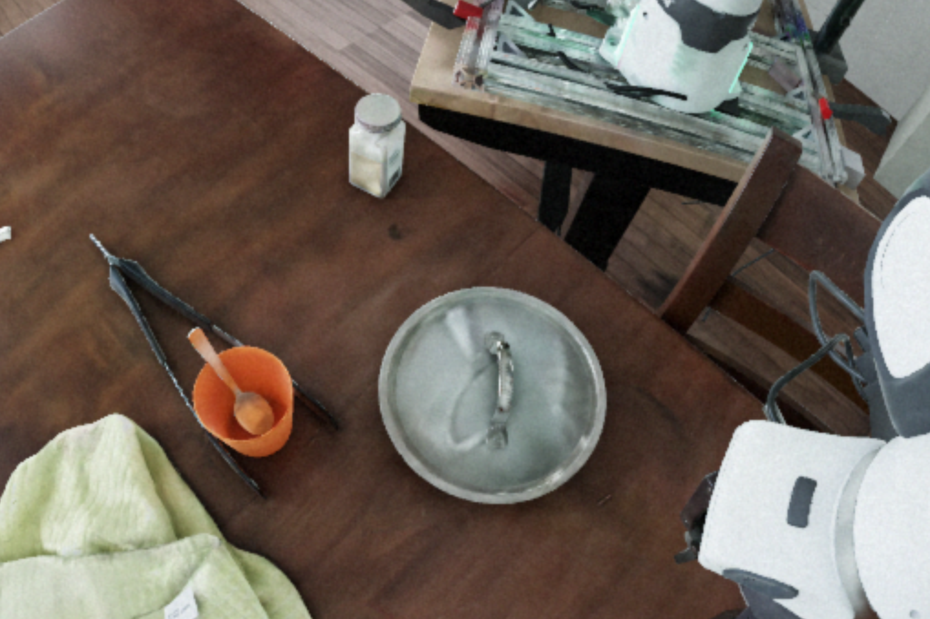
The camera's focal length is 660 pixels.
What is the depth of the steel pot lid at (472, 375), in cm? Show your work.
Physical size: about 19.4 cm
Opposite edges: (411, 314), (573, 476)
Size in pixels = sqrt((573 - 411)^2 + (476 - 314)^2) = 229 px
Depth = focal length * physical size / size in pixels = 660 * 19.4 / 229 = 55.9 cm
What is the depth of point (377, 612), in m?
0.480
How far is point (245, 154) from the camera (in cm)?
68.8
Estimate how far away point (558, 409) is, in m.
0.543
